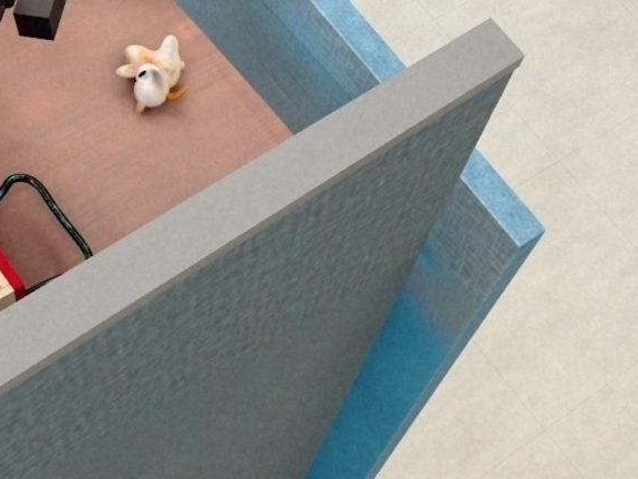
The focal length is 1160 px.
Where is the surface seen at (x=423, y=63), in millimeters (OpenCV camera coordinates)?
(64, -107, 708)

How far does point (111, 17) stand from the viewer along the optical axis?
3.474 ft

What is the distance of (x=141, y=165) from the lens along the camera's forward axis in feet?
3.25

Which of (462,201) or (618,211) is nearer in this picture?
(462,201)

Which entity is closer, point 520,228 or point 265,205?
point 265,205

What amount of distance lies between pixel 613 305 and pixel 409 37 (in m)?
0.60

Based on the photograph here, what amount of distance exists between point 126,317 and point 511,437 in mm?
1213

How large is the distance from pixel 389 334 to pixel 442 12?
1.10m

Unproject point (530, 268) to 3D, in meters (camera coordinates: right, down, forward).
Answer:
(0.343, 0.048, 1.883)

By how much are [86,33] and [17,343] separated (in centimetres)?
52.5

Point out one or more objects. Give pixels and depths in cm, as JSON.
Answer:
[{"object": "cream plush dog", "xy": [167, 61], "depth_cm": 100.8}]

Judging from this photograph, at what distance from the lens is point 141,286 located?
606 mm

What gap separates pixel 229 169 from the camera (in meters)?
1.00

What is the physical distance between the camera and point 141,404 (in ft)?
2.48

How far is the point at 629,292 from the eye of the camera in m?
1.89

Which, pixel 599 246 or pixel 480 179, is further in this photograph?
pixel 599 246

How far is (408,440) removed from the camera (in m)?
1.71

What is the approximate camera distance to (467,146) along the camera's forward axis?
2.643ft
